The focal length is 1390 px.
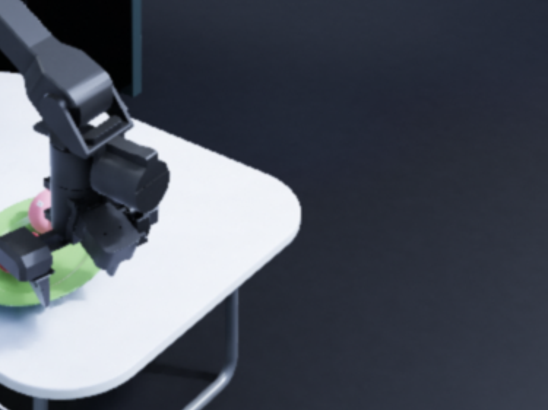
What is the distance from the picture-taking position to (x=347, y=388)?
1.986 m

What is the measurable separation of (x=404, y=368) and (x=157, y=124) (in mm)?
758

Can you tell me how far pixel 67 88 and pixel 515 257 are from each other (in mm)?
1089

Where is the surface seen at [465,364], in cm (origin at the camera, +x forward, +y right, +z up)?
(204.4, 27.7, -23.1)

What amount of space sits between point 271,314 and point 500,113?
0.760m

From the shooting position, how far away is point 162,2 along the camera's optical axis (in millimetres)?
2955

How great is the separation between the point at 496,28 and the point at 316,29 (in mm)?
378

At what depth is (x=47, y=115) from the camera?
1.389 metres

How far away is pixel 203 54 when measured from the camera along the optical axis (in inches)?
109.13

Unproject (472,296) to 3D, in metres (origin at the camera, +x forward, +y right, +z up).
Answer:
(2.175, 0.306, -0.142)

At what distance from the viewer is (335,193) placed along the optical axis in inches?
94.08

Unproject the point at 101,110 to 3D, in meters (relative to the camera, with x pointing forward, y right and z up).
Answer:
(1.410, -0.176, 0.097)

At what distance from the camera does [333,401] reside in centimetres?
196.2

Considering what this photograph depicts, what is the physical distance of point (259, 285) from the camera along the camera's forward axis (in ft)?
7.118

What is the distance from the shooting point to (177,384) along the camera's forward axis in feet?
6.473

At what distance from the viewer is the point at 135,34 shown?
2.548m

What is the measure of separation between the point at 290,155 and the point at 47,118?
111.9cm
